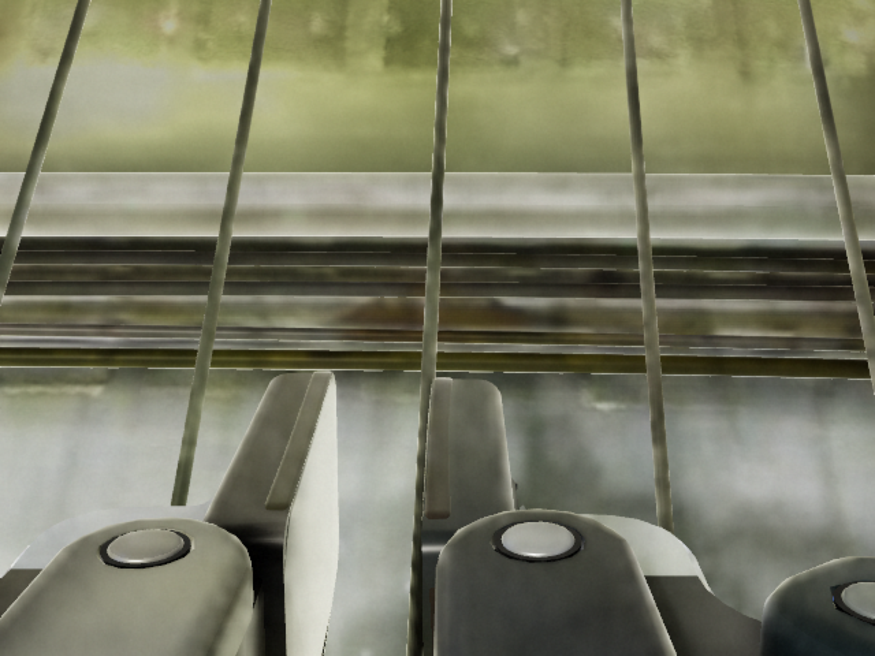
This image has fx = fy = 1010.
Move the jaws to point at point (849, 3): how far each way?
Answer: right: 0.097 m / up: 0.053 m
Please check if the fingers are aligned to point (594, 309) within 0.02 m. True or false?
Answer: false
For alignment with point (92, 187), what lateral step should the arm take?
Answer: left: 0.047 m
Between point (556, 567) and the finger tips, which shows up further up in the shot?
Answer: the finger tips
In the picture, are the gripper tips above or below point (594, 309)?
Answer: below
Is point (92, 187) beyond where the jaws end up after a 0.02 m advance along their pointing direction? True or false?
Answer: true
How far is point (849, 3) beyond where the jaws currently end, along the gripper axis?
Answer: 0.137 m
